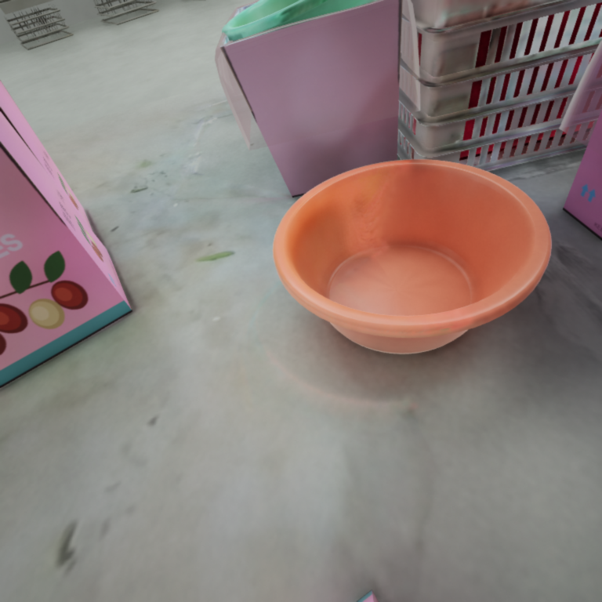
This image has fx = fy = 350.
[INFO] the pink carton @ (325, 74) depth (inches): 19.9
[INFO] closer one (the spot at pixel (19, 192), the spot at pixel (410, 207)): spot at pixel (19, 192)
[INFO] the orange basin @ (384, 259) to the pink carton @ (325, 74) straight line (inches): 11.1
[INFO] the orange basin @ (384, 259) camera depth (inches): 19.8
